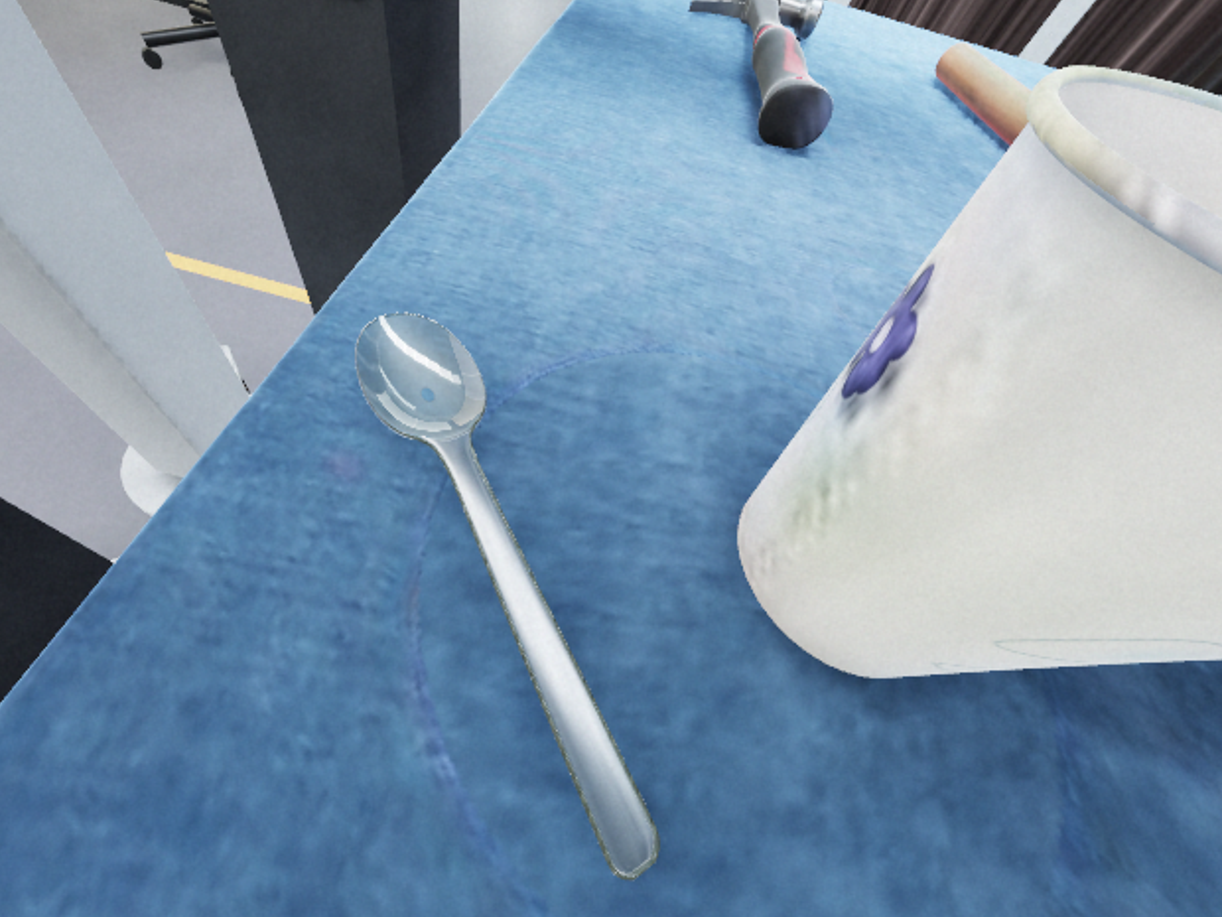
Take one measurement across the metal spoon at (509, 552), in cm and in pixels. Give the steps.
Physical size ≈ 13.3 cm
Edge pixels: (386, 315), (660, 843)
Apparent size = √((660 - 386)² + (843 - 315)²) = 595 px
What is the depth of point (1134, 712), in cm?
10.5
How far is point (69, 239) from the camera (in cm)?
27.2
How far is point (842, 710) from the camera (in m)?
0.095
